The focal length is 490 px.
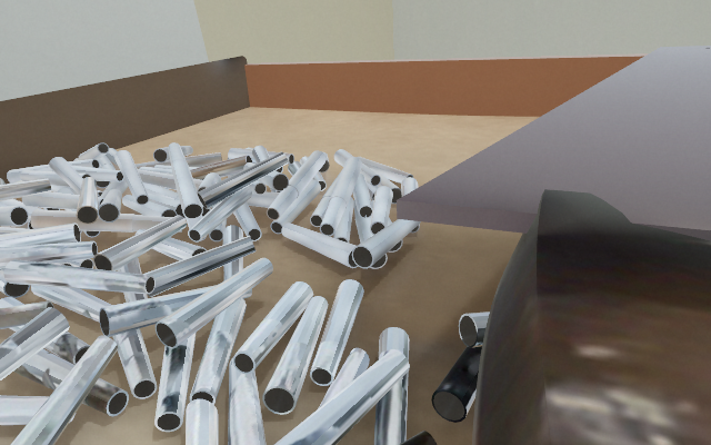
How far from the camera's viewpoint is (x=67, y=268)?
6.38 inches

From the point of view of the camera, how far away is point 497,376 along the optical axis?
0.071 metres

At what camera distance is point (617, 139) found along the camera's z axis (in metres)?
0.128

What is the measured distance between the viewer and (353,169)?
0.228 m

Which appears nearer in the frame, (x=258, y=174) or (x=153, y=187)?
(x=258, y=174)

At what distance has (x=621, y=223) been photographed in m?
0.080

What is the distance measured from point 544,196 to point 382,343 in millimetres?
60

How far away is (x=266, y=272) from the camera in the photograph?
0.158 m

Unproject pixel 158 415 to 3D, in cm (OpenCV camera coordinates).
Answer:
(-4.5, 4.4, 11.2)

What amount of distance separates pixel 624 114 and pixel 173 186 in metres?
0.208

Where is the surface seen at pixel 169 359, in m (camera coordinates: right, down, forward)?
(-0.048, 0.036, 0.128)

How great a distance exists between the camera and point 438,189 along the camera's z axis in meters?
0.101

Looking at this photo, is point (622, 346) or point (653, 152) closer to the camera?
point (622, 346)

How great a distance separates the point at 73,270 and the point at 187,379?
0.066 meters

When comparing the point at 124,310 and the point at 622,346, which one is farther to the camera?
the point at 124,310

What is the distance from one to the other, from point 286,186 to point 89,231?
0.301 ft

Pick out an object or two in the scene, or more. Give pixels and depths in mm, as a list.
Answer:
- silver metal tube [374, 229]: 188 mm

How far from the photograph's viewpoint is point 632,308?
6.3cm
